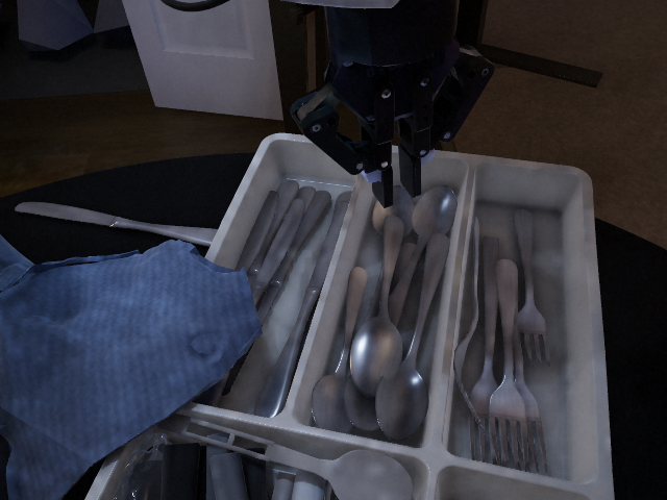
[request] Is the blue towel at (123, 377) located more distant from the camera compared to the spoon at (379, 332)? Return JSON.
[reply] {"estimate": false}
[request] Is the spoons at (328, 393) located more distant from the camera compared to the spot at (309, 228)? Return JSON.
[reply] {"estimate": false}
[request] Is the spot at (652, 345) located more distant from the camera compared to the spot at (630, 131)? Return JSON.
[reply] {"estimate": false}
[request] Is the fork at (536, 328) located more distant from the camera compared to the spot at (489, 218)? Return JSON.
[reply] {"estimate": false}
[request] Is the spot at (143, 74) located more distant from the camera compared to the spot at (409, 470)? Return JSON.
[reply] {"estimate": true}
